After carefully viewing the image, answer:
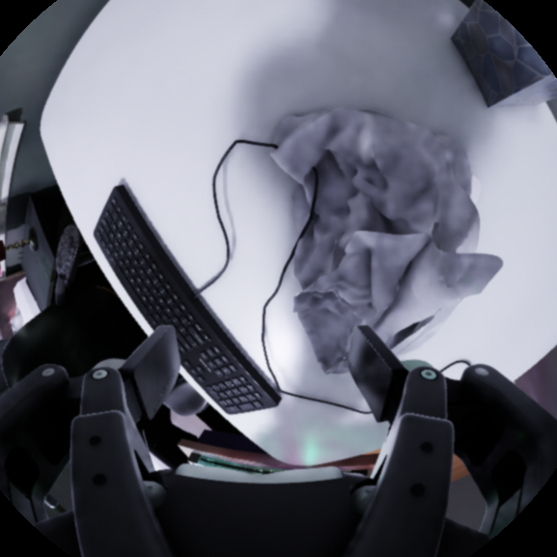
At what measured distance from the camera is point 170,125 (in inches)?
10.42

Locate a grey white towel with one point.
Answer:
(418, 271)

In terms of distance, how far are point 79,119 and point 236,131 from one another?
0.402m

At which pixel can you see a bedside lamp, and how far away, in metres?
(1,255), 0.436 metres

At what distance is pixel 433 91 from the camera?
17.3 centimetres

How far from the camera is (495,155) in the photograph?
17.5 cm

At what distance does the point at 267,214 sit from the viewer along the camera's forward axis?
27.7 cm

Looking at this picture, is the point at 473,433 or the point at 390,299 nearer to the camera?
the point at 473,433

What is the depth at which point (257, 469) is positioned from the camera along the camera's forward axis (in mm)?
478

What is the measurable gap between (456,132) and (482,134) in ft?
0.132

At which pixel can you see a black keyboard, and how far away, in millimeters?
[122, 246], 340 millimeters

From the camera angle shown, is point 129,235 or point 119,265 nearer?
point 129,235

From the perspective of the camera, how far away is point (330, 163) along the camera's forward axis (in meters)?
0.213

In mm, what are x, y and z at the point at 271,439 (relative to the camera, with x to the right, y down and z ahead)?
(-11, 341, 426)

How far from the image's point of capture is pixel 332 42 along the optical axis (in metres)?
0.181

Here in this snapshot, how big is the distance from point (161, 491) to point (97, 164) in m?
0.497

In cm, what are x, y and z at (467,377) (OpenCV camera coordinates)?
(5.4, 2.8, 4.9)

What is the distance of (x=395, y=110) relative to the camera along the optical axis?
0.647 feet

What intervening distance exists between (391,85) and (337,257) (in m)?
0.215

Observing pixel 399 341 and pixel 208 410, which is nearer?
pixel 399 341
